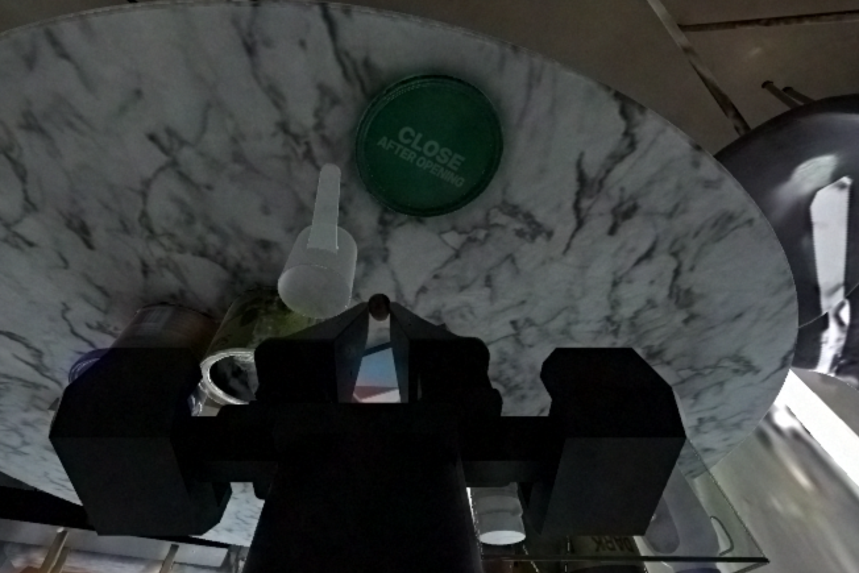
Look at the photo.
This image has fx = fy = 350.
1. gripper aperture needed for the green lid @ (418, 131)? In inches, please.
3.4 inches
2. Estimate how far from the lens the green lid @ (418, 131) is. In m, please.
0.199 meters
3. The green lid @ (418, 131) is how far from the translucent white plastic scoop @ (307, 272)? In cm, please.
13.0 centimeters
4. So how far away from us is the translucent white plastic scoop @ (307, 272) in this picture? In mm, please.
258 millimeters
